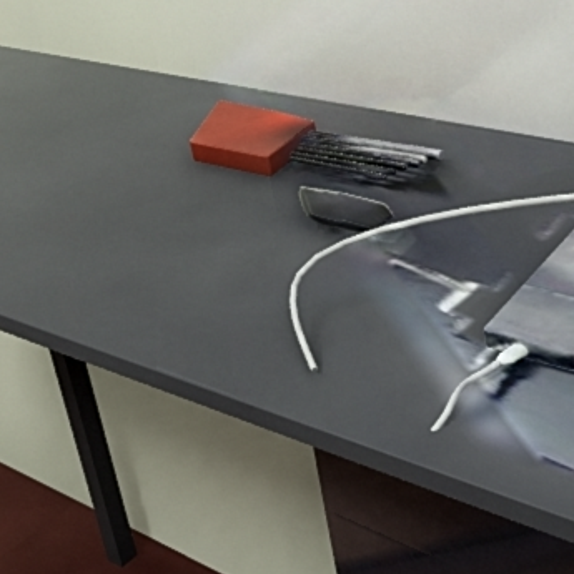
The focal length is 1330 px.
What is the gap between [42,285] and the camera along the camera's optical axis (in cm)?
99.3

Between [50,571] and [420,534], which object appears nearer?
[420,534]

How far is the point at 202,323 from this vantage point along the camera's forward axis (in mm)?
904

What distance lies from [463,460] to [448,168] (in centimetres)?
38.3

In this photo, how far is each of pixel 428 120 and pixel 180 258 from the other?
28.5 centimetres

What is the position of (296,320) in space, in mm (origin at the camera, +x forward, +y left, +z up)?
(854, -7, -21)

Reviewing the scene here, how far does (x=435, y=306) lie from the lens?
2.863 ft

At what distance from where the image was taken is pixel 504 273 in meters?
0.90

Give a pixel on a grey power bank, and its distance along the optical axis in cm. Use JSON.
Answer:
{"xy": [571, 318], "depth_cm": 80.7}

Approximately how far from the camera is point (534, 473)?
2.316ft

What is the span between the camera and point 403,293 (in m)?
0.90

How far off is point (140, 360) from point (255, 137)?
1.039ft

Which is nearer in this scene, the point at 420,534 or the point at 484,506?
the point at 484,506

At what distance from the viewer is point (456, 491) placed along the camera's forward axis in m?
0.72

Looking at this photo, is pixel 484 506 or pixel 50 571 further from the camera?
pixel 50 571

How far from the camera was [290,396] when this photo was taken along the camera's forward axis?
808 mm

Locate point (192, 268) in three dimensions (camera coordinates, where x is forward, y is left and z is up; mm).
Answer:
(977, 69, 14)

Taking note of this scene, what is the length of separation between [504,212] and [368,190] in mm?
122
